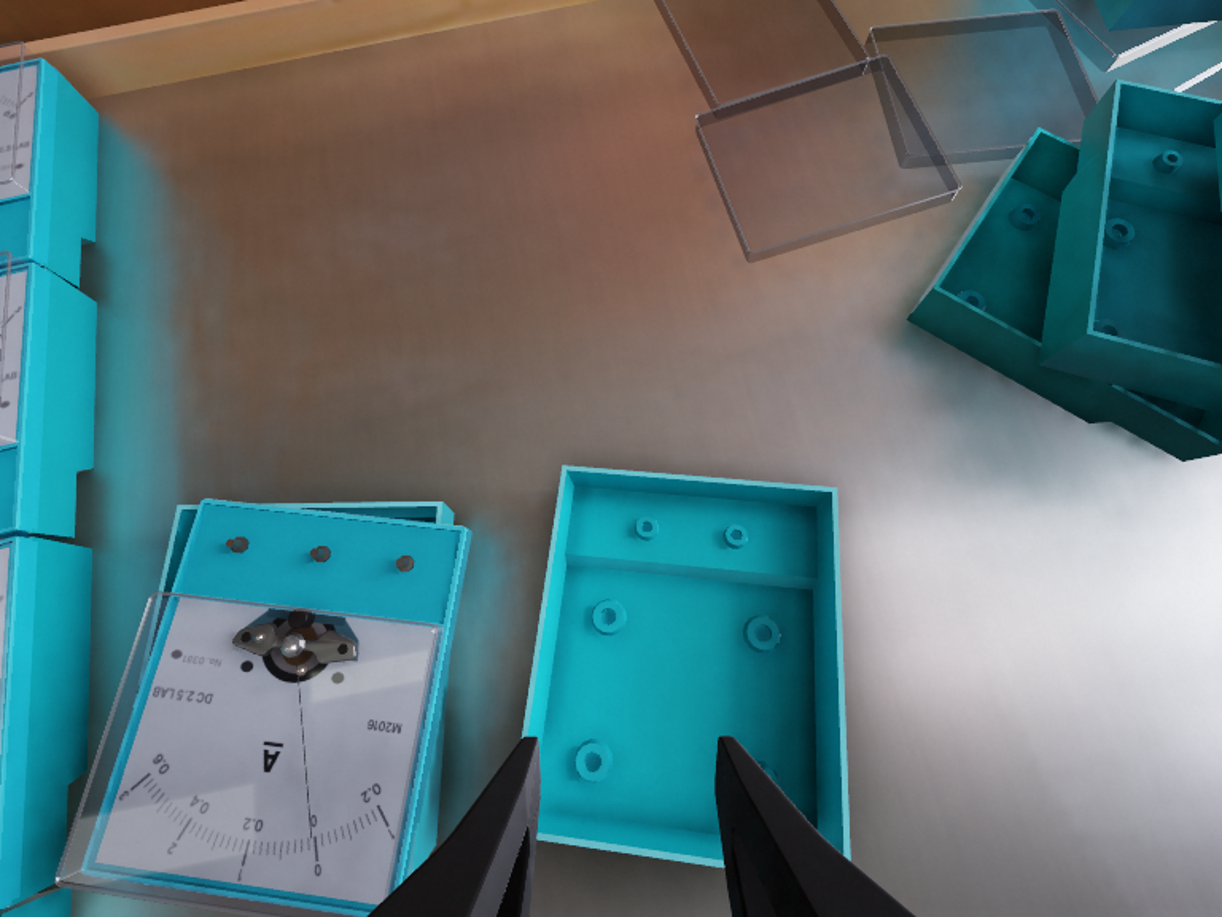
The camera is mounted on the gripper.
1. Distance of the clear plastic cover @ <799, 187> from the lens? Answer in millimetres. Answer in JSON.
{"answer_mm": 244}
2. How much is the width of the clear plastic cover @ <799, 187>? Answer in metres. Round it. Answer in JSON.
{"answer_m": 0.10}
